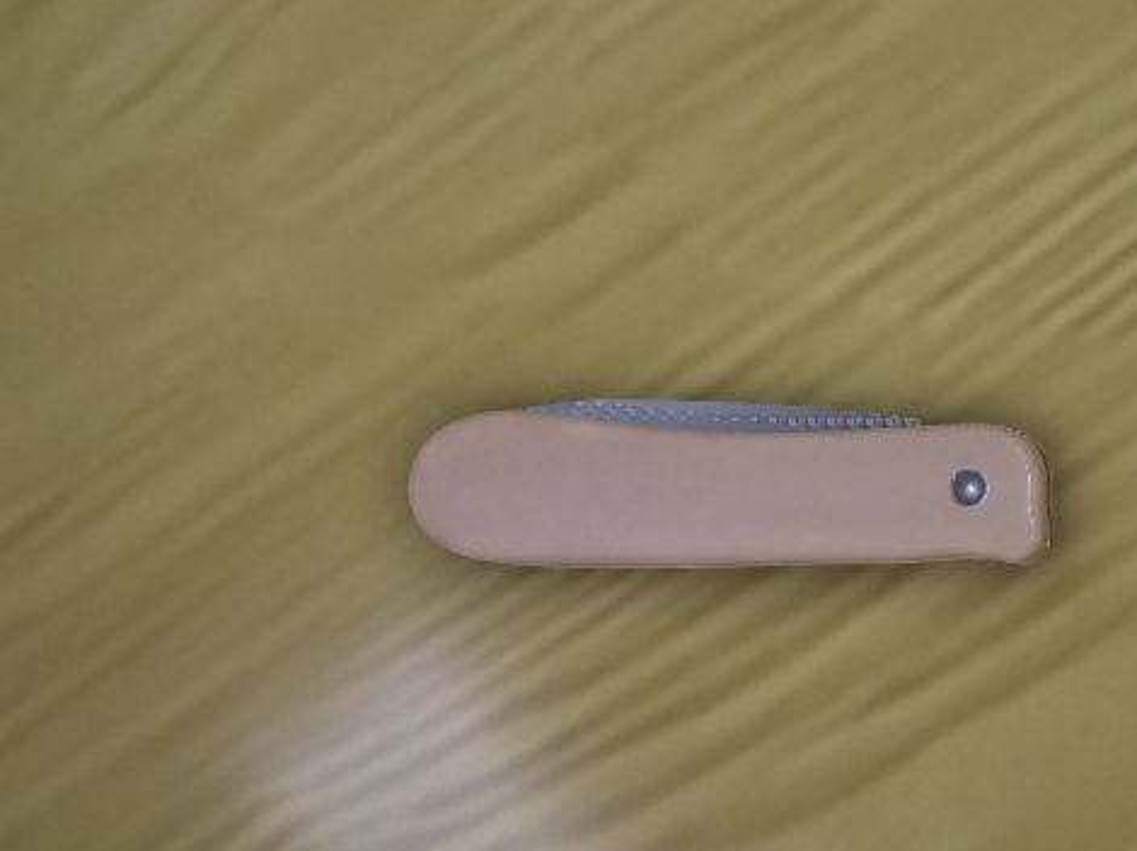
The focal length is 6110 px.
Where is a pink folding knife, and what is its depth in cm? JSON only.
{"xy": [678, 458], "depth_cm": 92.2}
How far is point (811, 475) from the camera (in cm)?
91.6
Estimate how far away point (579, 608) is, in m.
0.937
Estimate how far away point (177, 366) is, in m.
0.961
